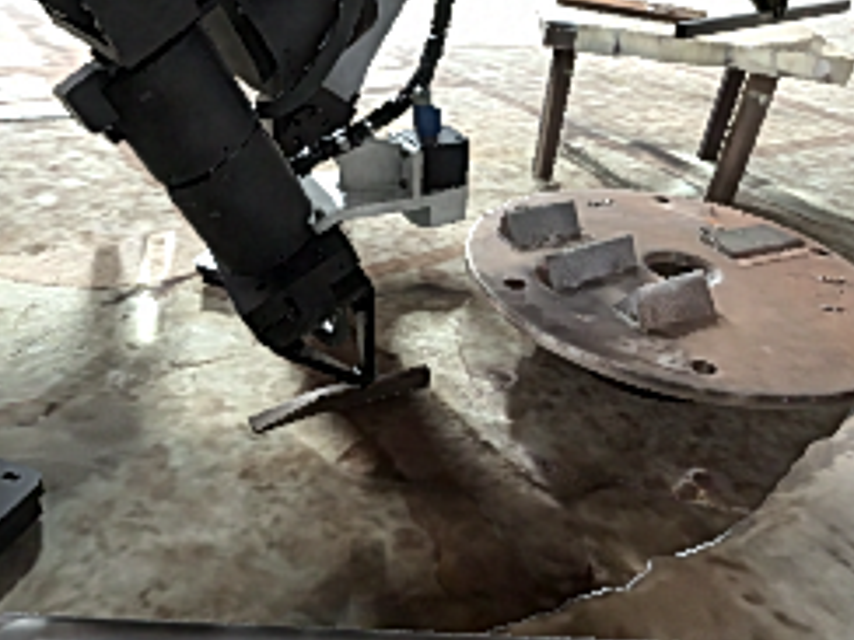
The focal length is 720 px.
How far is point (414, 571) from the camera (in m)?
0.405
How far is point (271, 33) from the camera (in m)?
0.305
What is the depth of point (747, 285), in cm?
54.6
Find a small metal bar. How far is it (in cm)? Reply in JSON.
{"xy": [404, 379], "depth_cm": 52.7}
